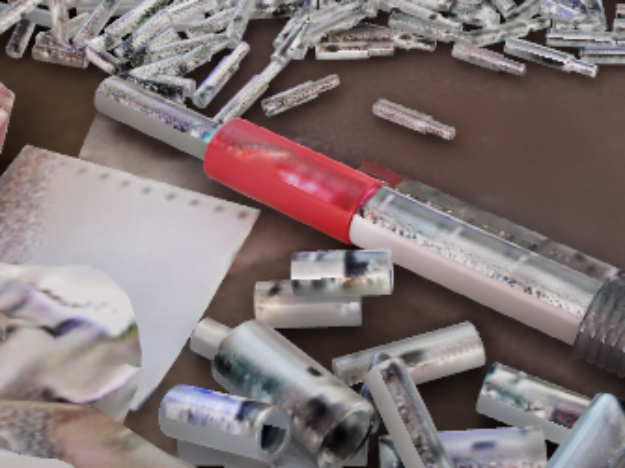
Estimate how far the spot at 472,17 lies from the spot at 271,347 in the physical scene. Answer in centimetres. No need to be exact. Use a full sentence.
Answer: The spot at 271,347 and the spot at 472,17 sit about 25cm from each other.
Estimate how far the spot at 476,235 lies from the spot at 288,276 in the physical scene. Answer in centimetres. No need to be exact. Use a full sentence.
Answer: The spot at 288,276 and the spot at 476,235 sit about 9cm from each other.
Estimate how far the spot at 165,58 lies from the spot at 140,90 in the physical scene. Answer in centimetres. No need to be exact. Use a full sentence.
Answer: The spot at 140,90 and the spot at 165,58 sit about 4cm from each other.
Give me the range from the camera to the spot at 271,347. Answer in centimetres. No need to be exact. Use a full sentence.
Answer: Seen from the camera, the spot at 271,347 lies at a depth of 43cm.
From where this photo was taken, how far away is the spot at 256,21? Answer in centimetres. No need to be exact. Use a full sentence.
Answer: The camera sees the spot at 256,21 at a depth of 62cm.
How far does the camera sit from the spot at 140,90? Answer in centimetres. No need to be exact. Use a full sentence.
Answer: The distance between the lens and the spot at 140,90 is 56cm.
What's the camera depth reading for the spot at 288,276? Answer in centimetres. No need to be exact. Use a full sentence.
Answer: From the lens, the spot at 288,276 is about 51cm away.
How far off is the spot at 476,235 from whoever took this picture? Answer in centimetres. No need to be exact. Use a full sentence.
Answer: The camera is separated from the spot at 476,235 by 48cm.
